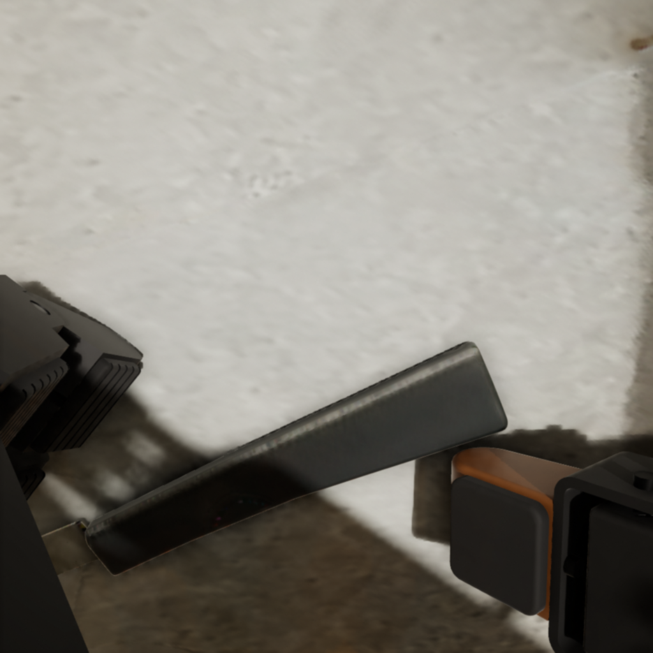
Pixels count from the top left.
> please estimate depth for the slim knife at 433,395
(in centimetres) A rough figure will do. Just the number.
14
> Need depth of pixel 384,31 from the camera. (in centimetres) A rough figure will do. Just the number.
13
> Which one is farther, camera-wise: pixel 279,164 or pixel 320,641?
pixel 320,641
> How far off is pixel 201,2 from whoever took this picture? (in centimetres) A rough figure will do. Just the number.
13
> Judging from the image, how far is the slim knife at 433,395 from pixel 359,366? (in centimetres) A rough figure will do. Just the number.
2
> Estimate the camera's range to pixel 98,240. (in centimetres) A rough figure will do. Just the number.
14
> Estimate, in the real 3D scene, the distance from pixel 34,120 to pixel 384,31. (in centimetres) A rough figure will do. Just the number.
7
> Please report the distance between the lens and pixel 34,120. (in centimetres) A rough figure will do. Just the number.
13
